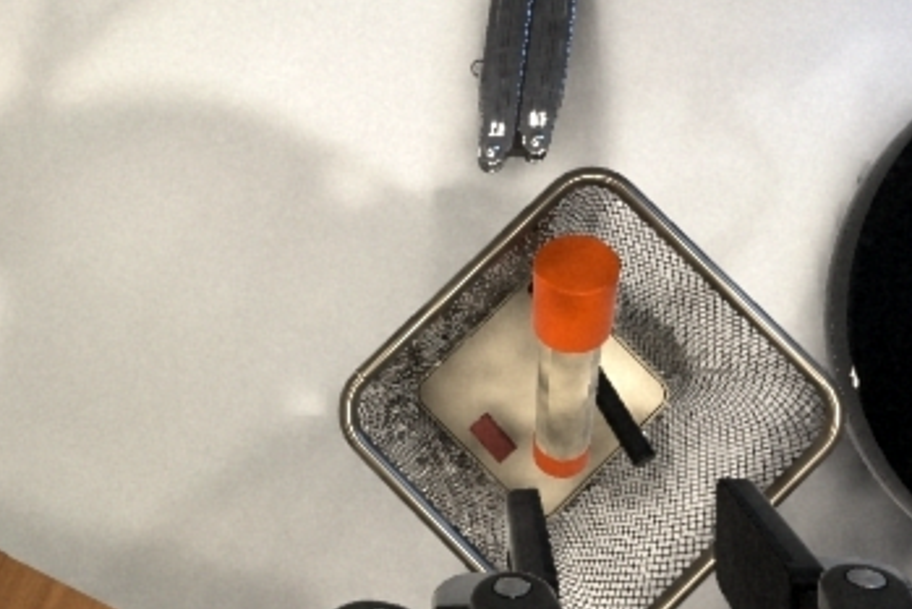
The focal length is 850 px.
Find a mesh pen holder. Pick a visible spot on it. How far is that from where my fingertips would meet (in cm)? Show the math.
Where the fingertips would meet: pixel (626, 524), depth: about 16.5 cm
Mesh pen holder: pixel (440, 382), depth: about 32.2 cm
Forward = object depth - fingertip depth = 32.2 - 16.5 = 15.7 cm
Right of the fingertips: about -3.7 cm
Down from the fingertips: about -1.2 cm
Straight-line distance = sqrt(forward^2 + right^2 + down^2) = sqrt(15.7^2 + (-3.7)^2 + (-1.2)^2) = 16.2 cm
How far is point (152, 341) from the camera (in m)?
0.328
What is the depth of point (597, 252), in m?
0.242
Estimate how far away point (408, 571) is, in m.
0.319
